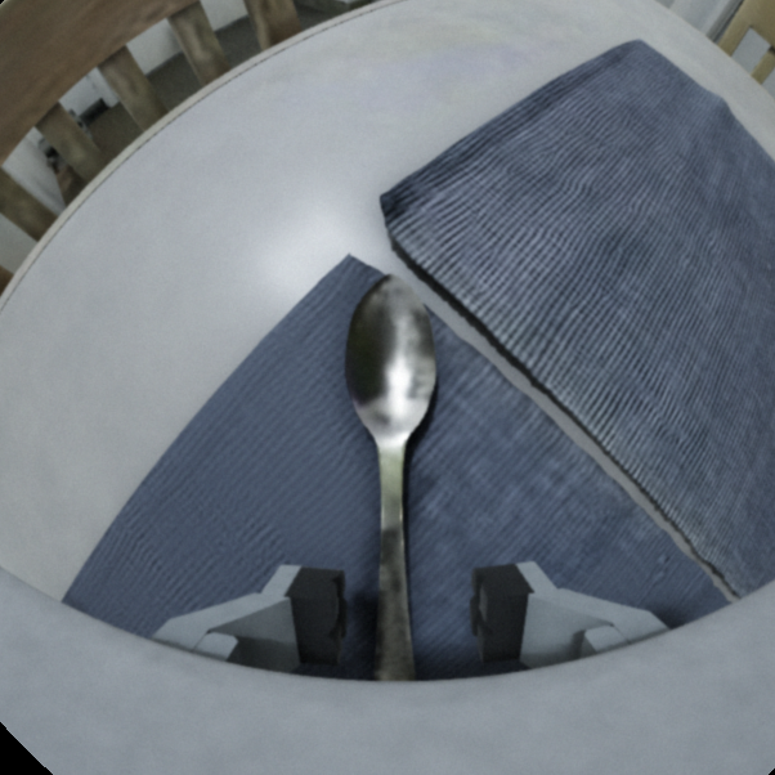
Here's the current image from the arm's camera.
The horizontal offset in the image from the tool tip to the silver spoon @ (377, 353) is 1 cm to the left.
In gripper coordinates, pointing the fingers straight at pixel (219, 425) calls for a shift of 7 cm to the left and 4 cm up.
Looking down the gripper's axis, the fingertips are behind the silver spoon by 5 cm.
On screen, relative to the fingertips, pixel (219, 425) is higher.
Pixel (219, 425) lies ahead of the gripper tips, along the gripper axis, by 4 cm.
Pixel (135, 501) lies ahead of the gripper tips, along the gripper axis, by 4 cm.
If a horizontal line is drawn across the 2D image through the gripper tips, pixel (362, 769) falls below it.
